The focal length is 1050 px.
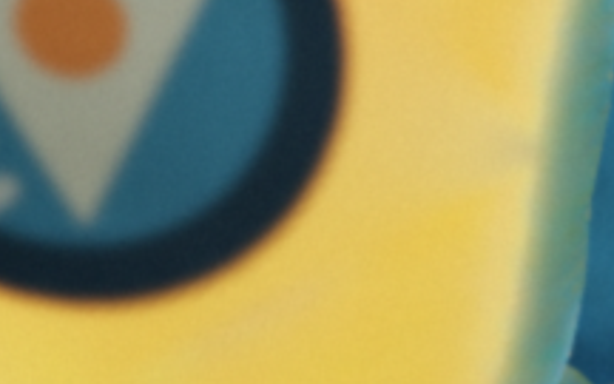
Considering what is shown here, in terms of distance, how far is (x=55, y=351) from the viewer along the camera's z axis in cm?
6.3

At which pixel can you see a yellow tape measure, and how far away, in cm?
(316, 152), 6.5 cm

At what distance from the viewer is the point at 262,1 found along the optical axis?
0.065 meters

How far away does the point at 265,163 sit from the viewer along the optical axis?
0.064 metres

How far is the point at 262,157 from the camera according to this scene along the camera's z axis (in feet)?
0.212

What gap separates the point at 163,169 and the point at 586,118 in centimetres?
2.8

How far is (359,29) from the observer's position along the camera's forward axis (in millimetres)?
66

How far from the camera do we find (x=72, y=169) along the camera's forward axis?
0.063 meters

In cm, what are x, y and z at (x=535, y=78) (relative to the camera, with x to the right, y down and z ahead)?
(1.4, -0.7, 6.9)

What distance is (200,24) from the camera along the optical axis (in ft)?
0.211

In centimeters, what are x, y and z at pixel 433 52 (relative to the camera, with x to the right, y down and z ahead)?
(0.8, -0.9, 6.6)

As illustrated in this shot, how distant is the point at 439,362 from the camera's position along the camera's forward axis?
67 mm
